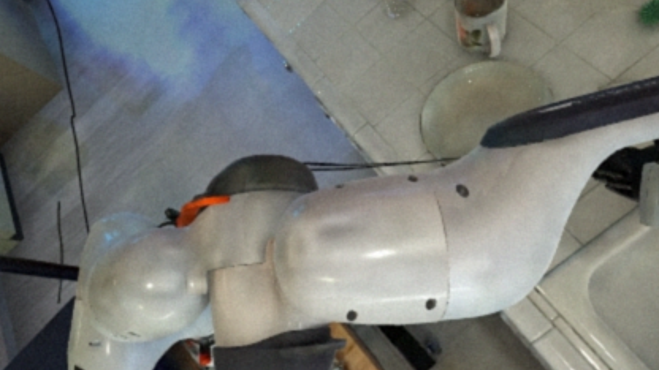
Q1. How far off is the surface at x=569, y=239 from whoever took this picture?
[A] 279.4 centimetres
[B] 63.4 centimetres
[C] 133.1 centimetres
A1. B

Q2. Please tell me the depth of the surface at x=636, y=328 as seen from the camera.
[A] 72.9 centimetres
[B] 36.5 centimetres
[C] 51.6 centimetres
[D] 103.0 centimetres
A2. A

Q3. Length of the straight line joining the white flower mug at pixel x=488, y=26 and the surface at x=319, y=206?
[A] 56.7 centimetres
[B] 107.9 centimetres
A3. A

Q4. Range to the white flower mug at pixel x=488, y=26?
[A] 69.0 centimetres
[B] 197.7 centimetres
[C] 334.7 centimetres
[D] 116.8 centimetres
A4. A

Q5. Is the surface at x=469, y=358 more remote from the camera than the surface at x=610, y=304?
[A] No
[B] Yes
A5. B

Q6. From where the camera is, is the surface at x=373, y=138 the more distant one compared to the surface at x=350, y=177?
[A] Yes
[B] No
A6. B

